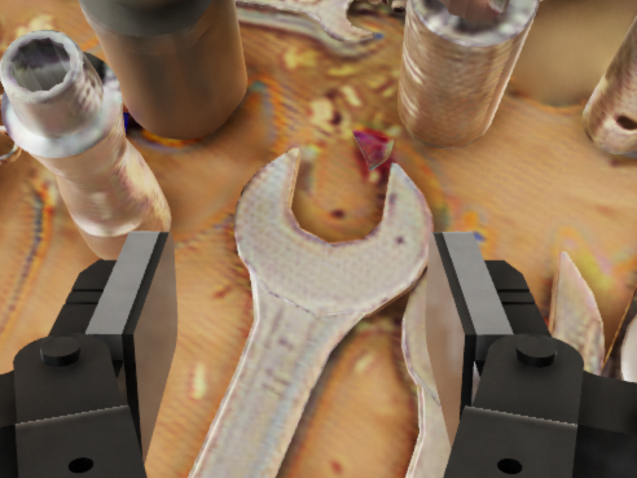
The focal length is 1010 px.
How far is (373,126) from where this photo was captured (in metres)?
0.289

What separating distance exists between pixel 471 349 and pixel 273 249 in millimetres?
137

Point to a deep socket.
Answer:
(449,25)

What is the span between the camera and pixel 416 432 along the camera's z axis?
0.262 meters

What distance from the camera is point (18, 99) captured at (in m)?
0.191

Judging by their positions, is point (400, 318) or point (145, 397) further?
point (400, 318)

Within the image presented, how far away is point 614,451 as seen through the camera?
0.410 ft

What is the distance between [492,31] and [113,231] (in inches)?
4.11

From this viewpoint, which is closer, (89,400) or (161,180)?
(89,400)

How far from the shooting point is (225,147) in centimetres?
28.8

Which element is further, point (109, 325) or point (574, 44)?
point (574, 44)

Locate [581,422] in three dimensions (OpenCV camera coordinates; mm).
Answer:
(32, 22, 126)

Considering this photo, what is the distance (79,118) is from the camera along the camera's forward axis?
201mm

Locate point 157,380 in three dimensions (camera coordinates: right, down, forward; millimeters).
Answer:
(-25, 22, 157)

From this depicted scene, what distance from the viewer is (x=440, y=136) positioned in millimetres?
278

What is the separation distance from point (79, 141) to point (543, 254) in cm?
13.4

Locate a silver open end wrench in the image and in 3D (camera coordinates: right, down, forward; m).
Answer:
[280, 375], at (-0.010, 0.035, 0.260)

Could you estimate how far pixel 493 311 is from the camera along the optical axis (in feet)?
0.468

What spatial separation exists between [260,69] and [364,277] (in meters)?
0.072
